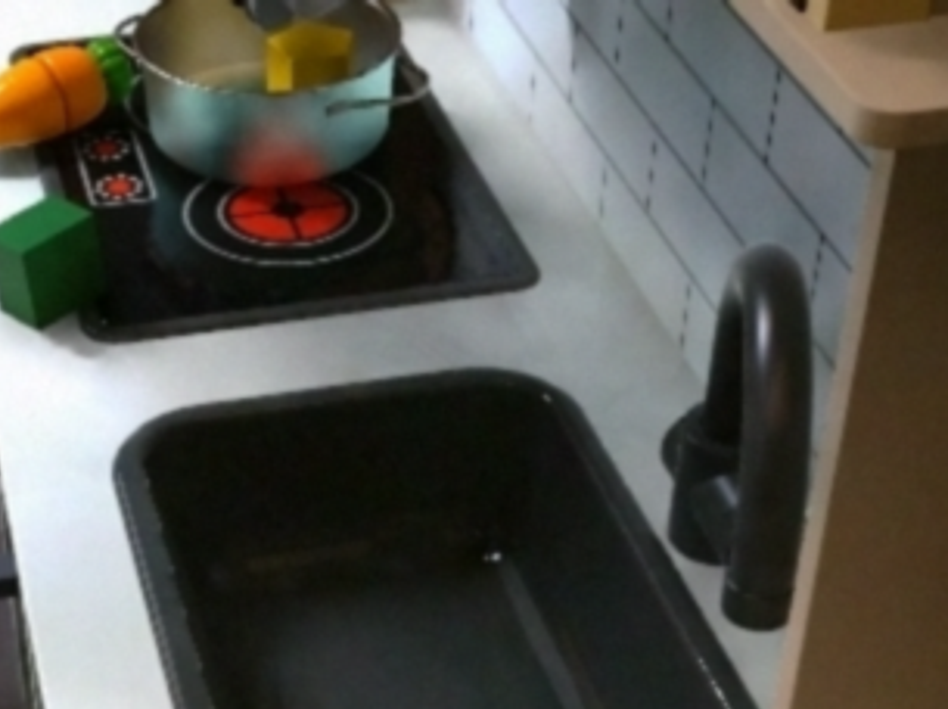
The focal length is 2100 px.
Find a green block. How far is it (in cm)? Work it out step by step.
Position in the image: (63, 268)
Edges: (21, 211), (71, 310)
Size in pixels = sqrt((71 - 21)^2 + (310 - 211)^2) = 111 px
Actual size ≈ 4.5 cm
Distance = focal length * actual size / size in pixels = 2100 * 4.5 / 111 = 85.1 cm
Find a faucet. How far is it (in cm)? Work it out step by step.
Position in the image: (753, 334)
Edges: (758, 242), (758, 631)
Size in pixels = 631 - 242 = 389 px
Actual size ≈ 11.5 cm
Distance = focal length * actual size / size in pixels = 2100 * 11.5 / 389 = 62.1 cm
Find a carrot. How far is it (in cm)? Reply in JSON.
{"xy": [26, 104], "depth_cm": 95.0}
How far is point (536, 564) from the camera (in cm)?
80.5
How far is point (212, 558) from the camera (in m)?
0.817
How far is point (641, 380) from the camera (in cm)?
81.7
